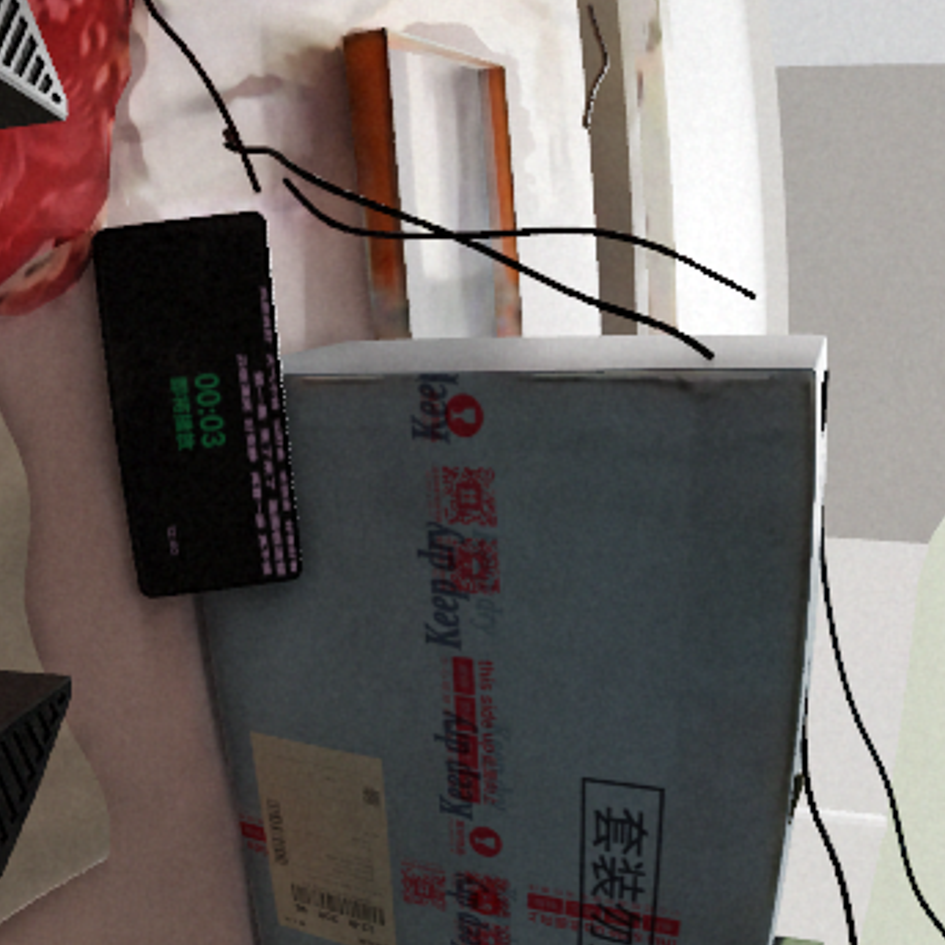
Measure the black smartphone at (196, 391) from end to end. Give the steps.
Real size ≈ 15.4 cm
Edges: (177, 220), (218, 589)
Size in pixels = √((218 − 177)² + (589 − 220)²) = 371 px
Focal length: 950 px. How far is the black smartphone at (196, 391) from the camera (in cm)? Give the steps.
Distance from the camera = focal length × real size ÷ size in pixels = 950 × 15.4 ÷ 371 = 39.4 cm
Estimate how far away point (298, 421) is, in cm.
38.4
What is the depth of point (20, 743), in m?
0.155
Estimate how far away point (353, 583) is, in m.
0.393
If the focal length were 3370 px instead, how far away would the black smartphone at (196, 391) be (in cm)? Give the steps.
Distance from the camera = focal length × real size ÷ size in pixels = 3370 × 15.4 ÷ 371 = 139.9 cm
